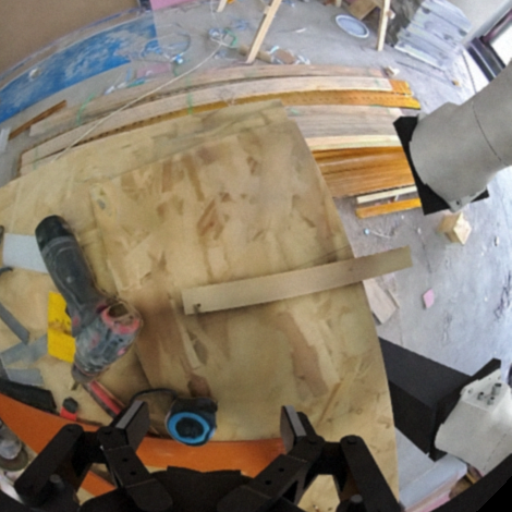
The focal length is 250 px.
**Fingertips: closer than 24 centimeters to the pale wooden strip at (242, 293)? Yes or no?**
yes

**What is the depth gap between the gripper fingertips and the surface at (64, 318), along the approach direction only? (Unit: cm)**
15.9 centimeters

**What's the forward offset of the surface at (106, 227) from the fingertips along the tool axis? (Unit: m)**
0.159 meters

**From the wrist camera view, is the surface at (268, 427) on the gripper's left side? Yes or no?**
no

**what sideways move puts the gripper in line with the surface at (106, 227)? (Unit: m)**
left 0.161 meters

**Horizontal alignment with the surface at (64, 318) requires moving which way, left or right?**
left

